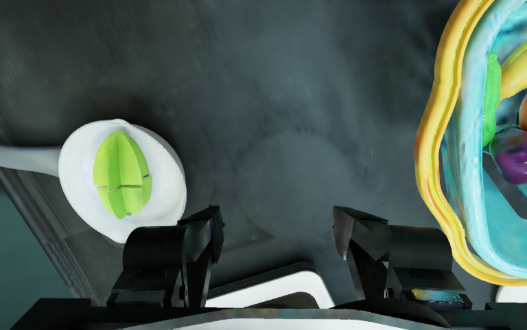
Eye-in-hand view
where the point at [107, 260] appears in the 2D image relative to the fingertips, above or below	below
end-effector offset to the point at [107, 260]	left 179 mm, down 122 mm and forward 177 mm
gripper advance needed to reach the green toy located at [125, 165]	117 mm
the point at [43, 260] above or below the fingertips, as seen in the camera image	below
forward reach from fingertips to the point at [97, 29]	132 mm
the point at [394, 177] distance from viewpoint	345 mm
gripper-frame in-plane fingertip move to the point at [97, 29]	left 145 mm and up 111 mm
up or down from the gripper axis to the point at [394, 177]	down
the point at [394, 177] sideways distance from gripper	right 113 mm
